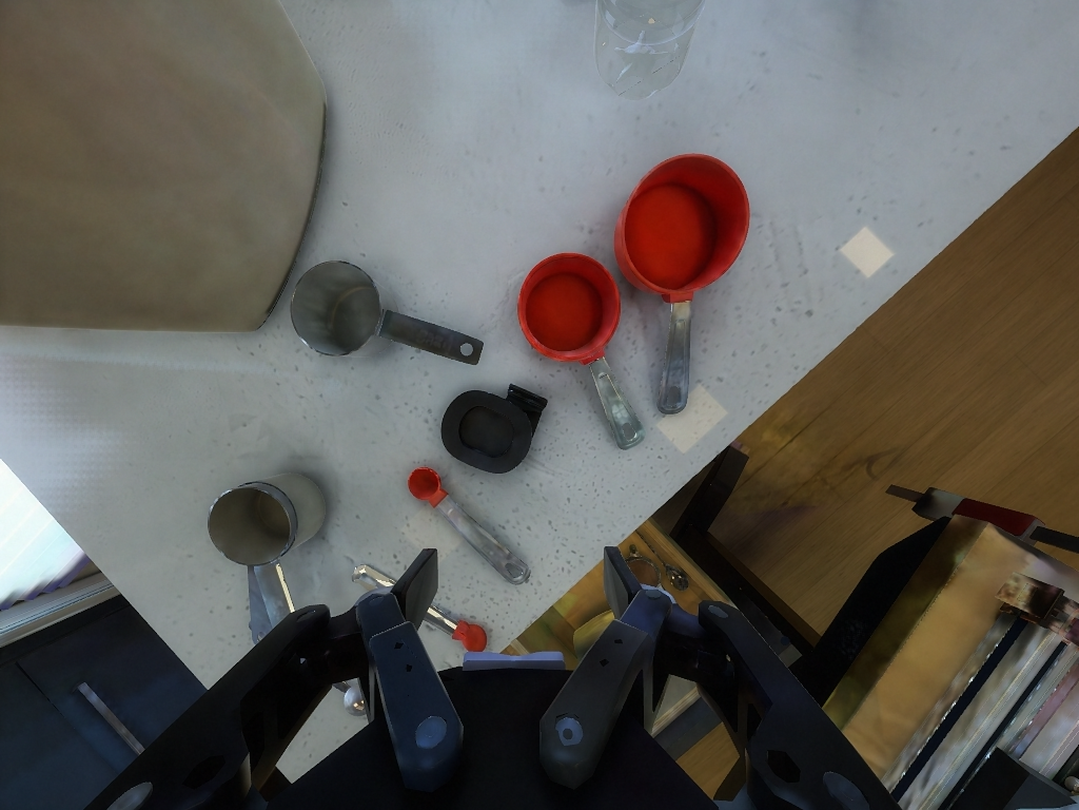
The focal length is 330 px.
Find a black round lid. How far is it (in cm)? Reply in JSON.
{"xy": [501, 446], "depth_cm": 23.3}
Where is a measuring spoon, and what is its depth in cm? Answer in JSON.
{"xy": [420, 483], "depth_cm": 24.6}
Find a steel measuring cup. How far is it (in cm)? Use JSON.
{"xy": [331, 291], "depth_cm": 24.0}
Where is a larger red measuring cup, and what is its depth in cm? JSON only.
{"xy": [704, 224], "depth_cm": 22.0}
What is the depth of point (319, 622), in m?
0.101
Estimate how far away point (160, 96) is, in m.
0.146
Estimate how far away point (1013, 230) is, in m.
1.049
